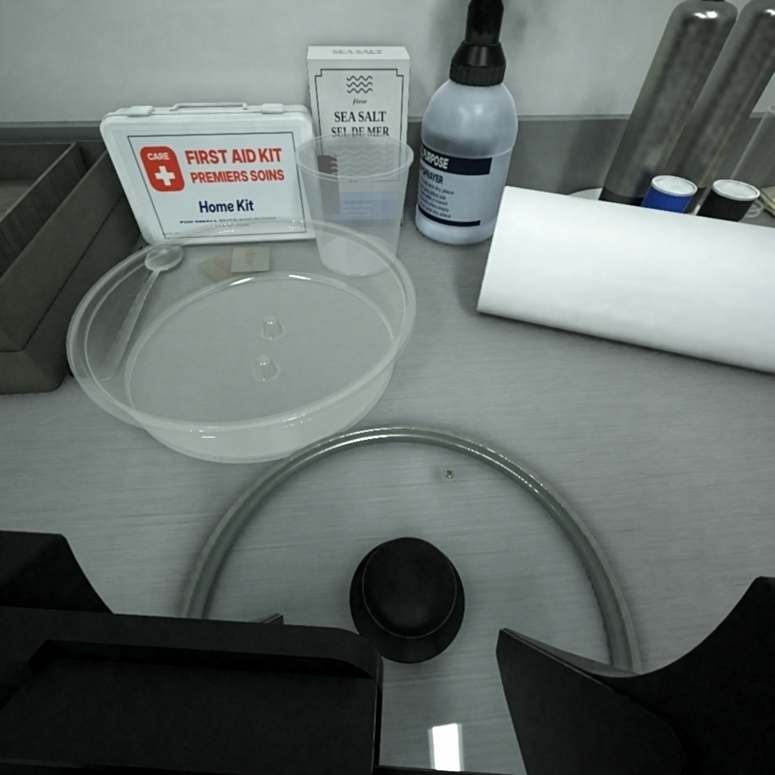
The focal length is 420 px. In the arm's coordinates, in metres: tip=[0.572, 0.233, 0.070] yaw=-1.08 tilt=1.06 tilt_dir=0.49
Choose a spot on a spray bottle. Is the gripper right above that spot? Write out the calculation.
Spray bottle: at (471, 184)
Where the gripper would land: (386, 663)
Offset right in the image ≈ 0.068 m
Offset up in the image ≈ 0.428 m
Image right, in the arm's axes = (cos(yaw), sin(yaw)) = (cos(-1.08), sin(-1.08)) = (0.471, -0.882)
Image up, in the arm's axes = (-sin(yaw), cos(yaw)) = (0.882, 0.471)
Move = offset right * image right + offset up * image up = 0.068 * (0.471, -0.882) + 0.428 * (0.882, 0.471) = (0.410, 0.142) m
Goal = tip + move = (0.572, 0.233) + (0.410, 0.142) = (0.982, 0.375) m
Length of the move = sqrt(0.410^2 + 0.142^2) = 0.434 m
Lined up (within 0.02 m)? 0.434 >= 0.02, so no
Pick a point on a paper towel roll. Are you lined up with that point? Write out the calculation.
Paper towel roll: at (694, 261)
Where the gripper would land: (386, 663)
Offset right in the image ≈ 0.225 m
Offset up in the image ≈ 0.269 m
Image right, in the arm's axes = (cos(yaw), sin(yaw)) = (cos(-1.08), sin(-1.08)) = (0.471, -0.882)
Image up, in the arm's axes = (-sin(yaw), cos(yaw)) = (0.882, 0.471)
Move = offset right * image right + offset up * image up = 0.225 * (0.471, -0.882) + 0.269 * (0.882, 0.471) = (0.343, -0.072) m
Goal = tip + move = (0.572, 0.233) + (0.343, -0.072) = (0.915, 0.161) m
Length of the move = sqrt(0.343^2 + (-0.072)^2) = 0.350 m
Lined up (within 0.02 m)? 0.350 >= 0.02, so no
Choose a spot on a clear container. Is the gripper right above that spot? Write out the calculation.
Clear container: at (198, 319)
Where the gripper would land: (386, 663)
Offset right in the image ≈ -0.195 m
Offset up in the image ≈ 0.272 m
Image right, in the arm's axes = (cos(yaw), sin(yaw)) = (cos(-1.08), sin(-1.08)) = (0.471, -0.882)
Image up, in the arm's axes = (-sin(yaw), cos(yaw)) = (0.882, 0.471)
Move = offset right * image right + offset up * image up = -0.195 * (0.471, -0.882) + 0.272 * (0.882, 0.471) = (0.148, 0.300) m
Goal = tip + move = (0.572, 0.233) + (0.148, 0.300) = (0.720, 0.533) m
Length of the move = sqrt(0.148^2 + 0.300^2) = 0.335 m
Lined up (within 0.02 m)? 0.335 >= 0.02, so no
